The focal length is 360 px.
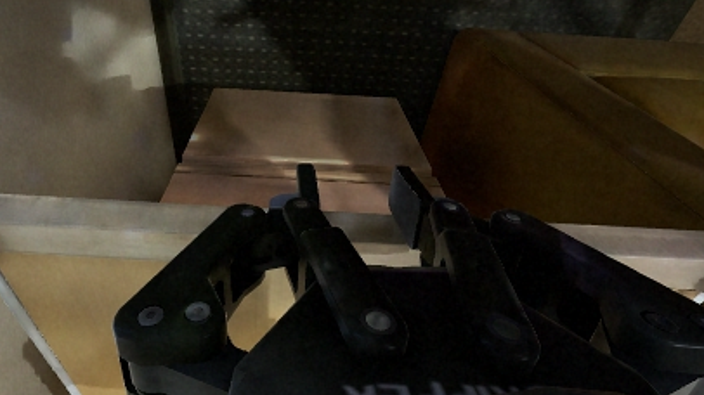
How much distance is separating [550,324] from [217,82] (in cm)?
83.3

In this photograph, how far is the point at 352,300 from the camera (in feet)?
0.263

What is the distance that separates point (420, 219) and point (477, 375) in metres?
0.071

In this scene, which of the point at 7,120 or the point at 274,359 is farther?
the point at 7,120

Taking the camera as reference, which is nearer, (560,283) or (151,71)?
(560,283)

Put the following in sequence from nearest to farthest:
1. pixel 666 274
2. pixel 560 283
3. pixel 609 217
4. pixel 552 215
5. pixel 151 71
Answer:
1. pixel 560 283
2. pixel 666 274
3. pixel 609 217
4. pixel 552 215
5. pixel 151 71

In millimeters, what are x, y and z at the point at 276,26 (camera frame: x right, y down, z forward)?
(-169, -365, 726)

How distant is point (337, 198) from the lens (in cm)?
49.4

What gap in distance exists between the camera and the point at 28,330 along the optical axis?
180 mm

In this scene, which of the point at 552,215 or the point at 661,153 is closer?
the point at 661,153

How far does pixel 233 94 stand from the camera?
68.9 centimetres

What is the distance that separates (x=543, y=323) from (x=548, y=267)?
40mm

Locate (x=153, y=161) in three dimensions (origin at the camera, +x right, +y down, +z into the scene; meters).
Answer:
(-0.403, -0.071, 0.655)

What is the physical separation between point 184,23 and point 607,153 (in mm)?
736

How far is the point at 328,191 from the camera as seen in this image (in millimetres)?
502

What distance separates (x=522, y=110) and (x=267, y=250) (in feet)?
1.623

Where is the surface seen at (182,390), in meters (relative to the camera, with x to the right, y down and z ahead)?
(-0.037, 0.041, 0.074)

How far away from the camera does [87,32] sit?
15.51 inches

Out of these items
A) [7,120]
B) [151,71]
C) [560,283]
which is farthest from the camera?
[151,71]

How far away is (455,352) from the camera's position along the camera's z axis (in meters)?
0.081

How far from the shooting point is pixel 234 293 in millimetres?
113

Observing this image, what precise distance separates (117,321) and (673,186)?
16.62 inches

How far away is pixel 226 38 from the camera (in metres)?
0.722
